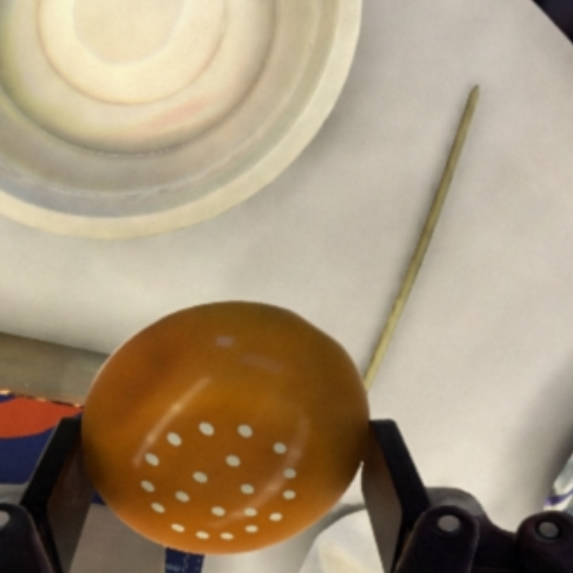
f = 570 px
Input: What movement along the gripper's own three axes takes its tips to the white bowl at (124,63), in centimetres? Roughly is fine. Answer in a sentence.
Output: Using the gripper's own axes, the move from the fingertips to the white bowl at (124,63) is 4 cm to the left, 10 cm up and 10 cm forward.
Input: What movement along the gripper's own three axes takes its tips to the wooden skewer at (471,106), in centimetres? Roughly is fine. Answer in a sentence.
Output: Using the gripper's own axes, the move from the fingertips to the wooden skewer at (471,106) is 10 cm to the right, 9 cm up and 10 cm forward.
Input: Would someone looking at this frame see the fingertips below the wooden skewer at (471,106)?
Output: Yes.
